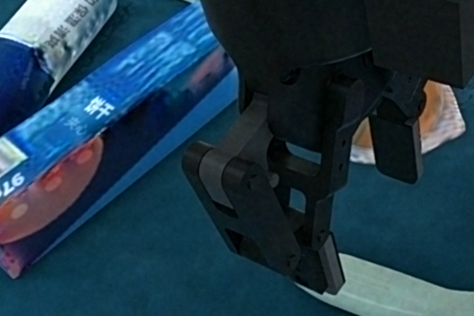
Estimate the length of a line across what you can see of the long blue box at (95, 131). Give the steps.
Real span ≈ 6.9 cm
Opposite edges: (67, 91), (132, 183)
Span in pixels = √((132 − 67)² + (183 − 91)²) = 113 px
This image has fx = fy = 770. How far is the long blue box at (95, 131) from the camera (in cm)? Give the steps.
Depth = focal length × real span ÷ span in pixels = 770 × 6.9 ÷ 113 = 47.0 cm
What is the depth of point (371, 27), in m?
0.188
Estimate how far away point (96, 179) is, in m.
0.449
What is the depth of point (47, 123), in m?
0.451
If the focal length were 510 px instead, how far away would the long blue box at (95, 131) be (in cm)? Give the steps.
Depth = focal length × real span ÷ span in pixels = 510 × 6.9 ÷ 113 = 31.1 cm
